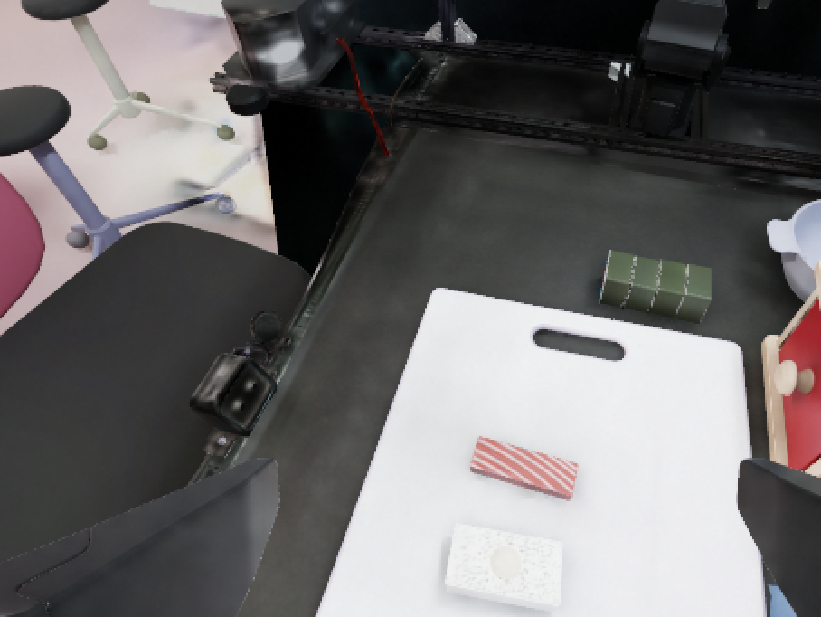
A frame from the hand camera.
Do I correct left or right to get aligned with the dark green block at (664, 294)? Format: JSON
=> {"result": "right"}
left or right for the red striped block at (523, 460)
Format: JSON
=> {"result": "right"}
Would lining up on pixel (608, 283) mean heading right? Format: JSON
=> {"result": true}
